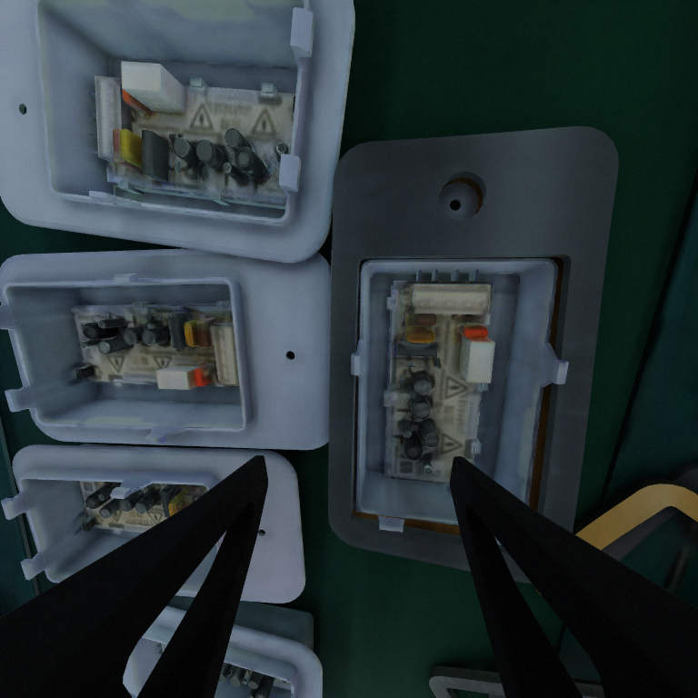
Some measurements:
**How far away from the viewer does the grey gasket near x=563, y=216 sit?
A. 9.8 centimeters
B. 16.1 centimeters**
A.

**Which is at less depth: the spot at x=548, y=593 or the spot at x=52, y=401?
A. the spot at x=52, y=401
B. the spot at x=548, y=593**
B.

**Checking: how far is the grey gasket near x=563, y=216 from the spot at x=308, y=310?
A. 10.3 centimeters
B. 14.8 centimeters**
A.

**For the log: distance between the spot at x=613, y=310 and the spot at x=620, y=64?
A. 6.4 centimeters
B. 10.2 centimeters
C. 16.4 centimeters
D. 26.2 centimeters**
B.

**For this photo, is the spot at x=217, y=557 or the spot at x=613, y=310 closer to the camera?
A. the spot at x=613, y=310
B. the spot at x=217, y=557**
B.

